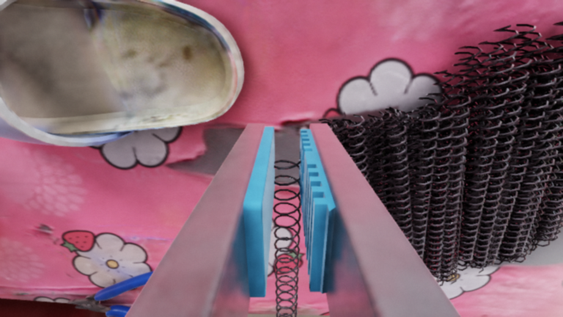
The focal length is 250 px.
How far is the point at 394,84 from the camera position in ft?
0.491

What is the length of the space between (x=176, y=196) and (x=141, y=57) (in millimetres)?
102

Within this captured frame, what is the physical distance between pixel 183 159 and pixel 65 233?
13.7 cm

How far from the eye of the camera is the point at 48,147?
0.568ft

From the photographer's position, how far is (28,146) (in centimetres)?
17.3

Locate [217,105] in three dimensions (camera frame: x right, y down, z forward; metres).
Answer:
(-0.036, -0.030, 0.141)

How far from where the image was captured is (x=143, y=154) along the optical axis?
0.175 m

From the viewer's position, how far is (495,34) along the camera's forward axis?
136 mm

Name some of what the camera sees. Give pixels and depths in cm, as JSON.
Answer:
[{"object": "blue handled cutters", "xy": [108, 293], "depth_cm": 23.8}]

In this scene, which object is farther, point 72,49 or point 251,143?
point 72,49

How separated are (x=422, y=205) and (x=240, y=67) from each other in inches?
5.84

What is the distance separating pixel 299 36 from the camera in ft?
0.451

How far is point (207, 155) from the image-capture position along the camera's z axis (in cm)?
17.5

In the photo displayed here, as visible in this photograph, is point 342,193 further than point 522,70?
No

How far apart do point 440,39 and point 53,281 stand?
37.9 centimetres

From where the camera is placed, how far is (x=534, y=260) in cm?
22.4

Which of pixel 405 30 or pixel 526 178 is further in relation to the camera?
pixel 526 178

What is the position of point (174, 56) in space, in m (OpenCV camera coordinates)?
(-0.057, -0.054, 0.132)
